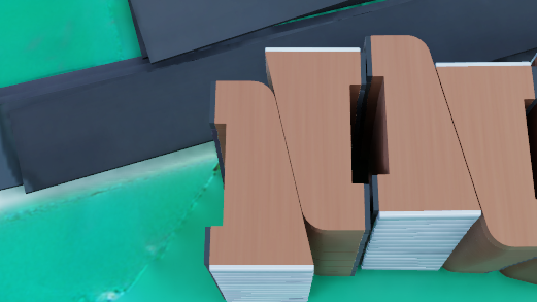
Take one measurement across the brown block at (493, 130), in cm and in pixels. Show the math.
True size ≈ 15.6 cm
Edges: (485, 61), (508, 250)
Apparent size = sqrt((508 - 485)^2 + (250 - 61)^2) = 190 px
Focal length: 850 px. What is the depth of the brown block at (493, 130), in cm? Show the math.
Distance from the camera = focal length * true size / apparent size = 850 * 15.6 / 190 = 69.8 cm
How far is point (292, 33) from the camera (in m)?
0.94
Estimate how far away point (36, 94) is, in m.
0.93
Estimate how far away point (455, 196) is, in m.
0.66
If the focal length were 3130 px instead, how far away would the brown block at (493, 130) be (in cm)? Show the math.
Distance from the camera = focal length * true size / apparent size = 3130 * 15.6 / 190 = 257.0 cm
